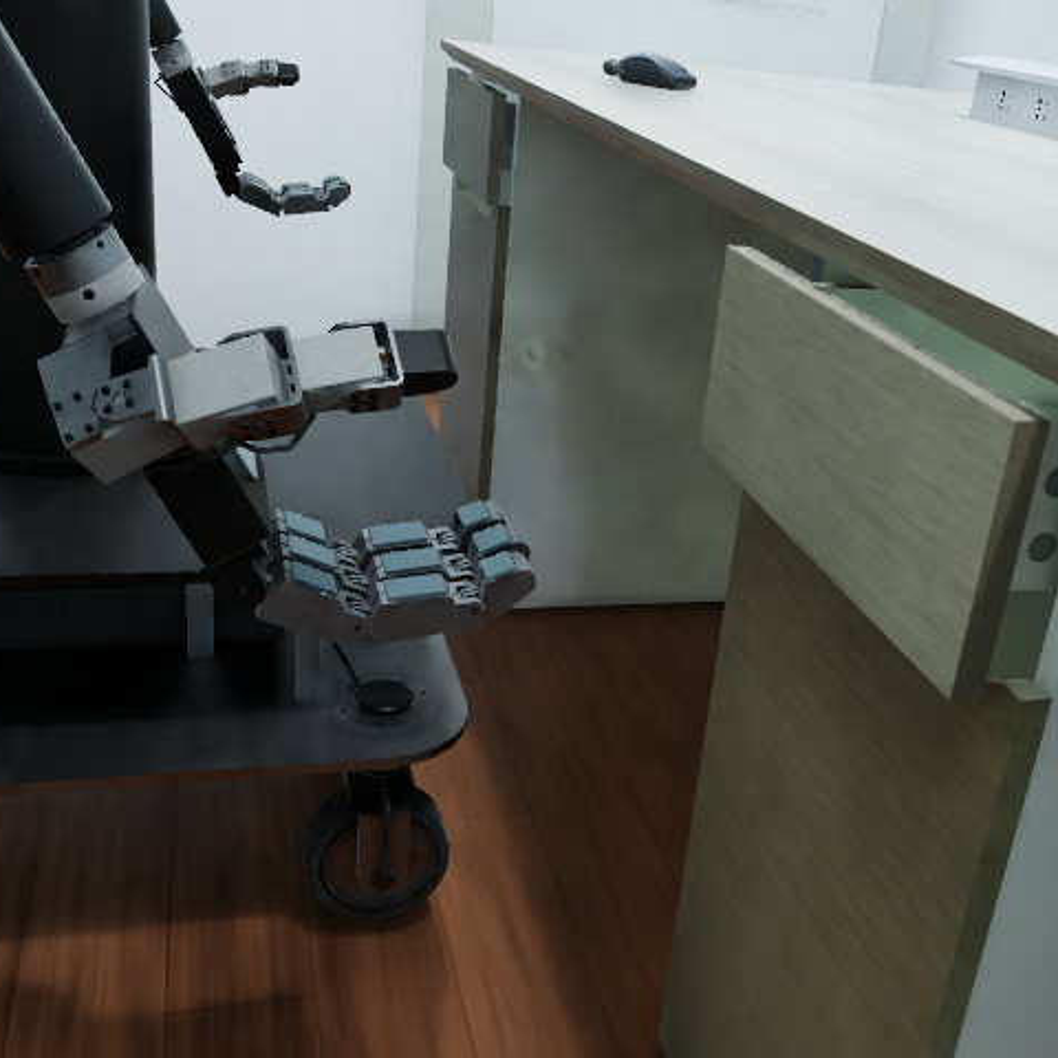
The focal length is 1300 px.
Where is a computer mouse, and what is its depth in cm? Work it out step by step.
Pixel: (635, 67)
Edges: (614, 62), (696, 77)
Apparent span = √((696 − 614)² + (77 − 62)²) = 83 px
Physical span ≈ 9.7 cm
Depth = focal length × physical span ÷ apparent span = 1300 × 9.7 ÷ 83 = 151.9 cm
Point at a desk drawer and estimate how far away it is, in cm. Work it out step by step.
Pixel: (477, 100)
Edges: (474, 193), (482, 82)
Apparent span = √((482 − 474)² + (193 − 82)²) = 111 px
Physical span ≈ 13.6 cm
Depth = focal length × physical span ÷ apparent span = 1300 × 13.6 ÷ 111 = 159.3 cm
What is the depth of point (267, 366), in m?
0.54
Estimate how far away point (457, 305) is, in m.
1.89
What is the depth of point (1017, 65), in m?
1.49
